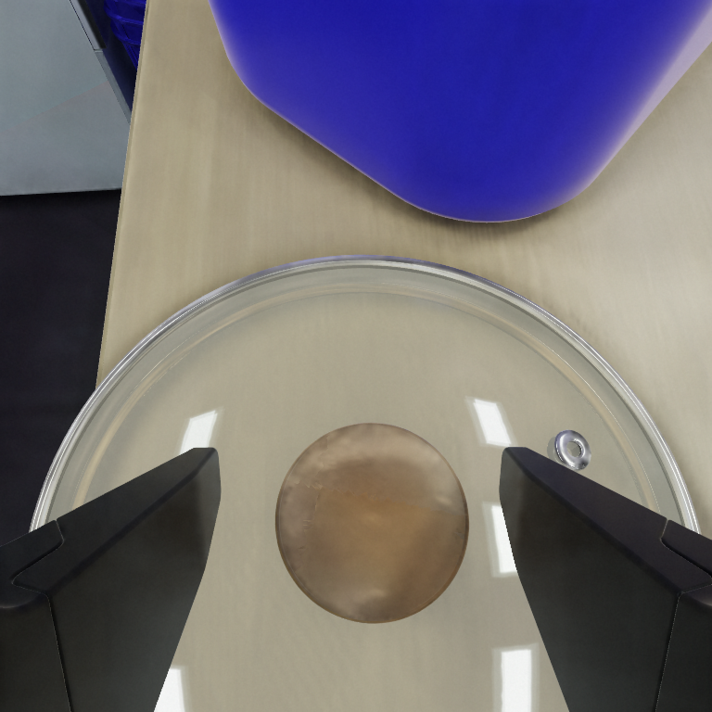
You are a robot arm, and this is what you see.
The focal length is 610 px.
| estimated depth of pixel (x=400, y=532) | 11 centimetres |
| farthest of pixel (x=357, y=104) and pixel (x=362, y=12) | pixel (x=357, y=104) |
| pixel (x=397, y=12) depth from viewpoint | 13 centimetres |
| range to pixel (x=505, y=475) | 11 centimetres |
